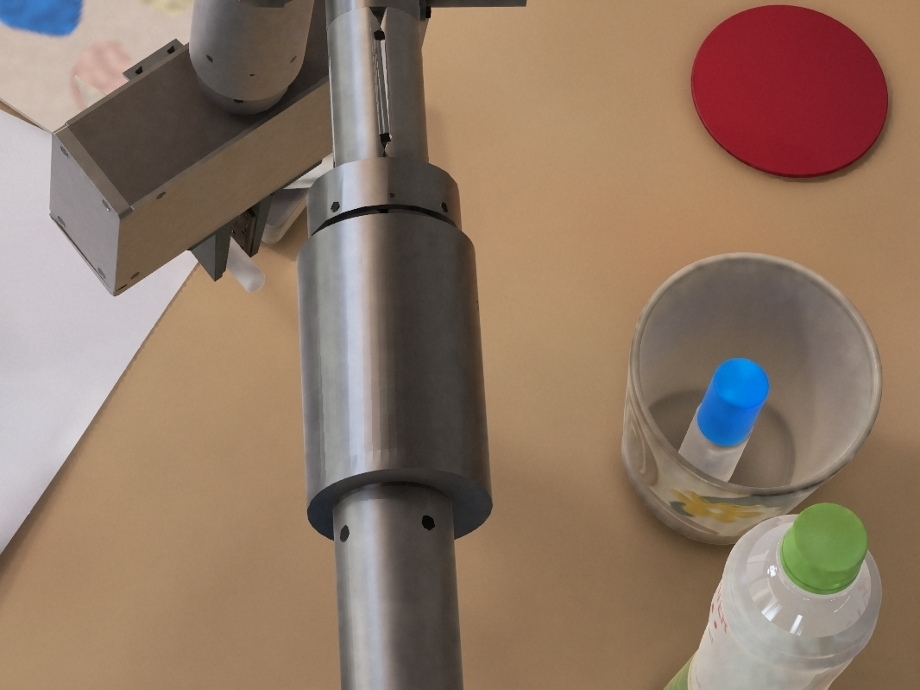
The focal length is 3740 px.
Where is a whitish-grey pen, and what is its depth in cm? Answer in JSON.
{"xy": [237, 264], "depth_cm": 157.1}
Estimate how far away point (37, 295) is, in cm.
165.1
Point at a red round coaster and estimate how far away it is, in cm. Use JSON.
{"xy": [799, 96], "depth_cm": 174.1}
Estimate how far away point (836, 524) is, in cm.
142.5
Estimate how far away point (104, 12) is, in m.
1.718
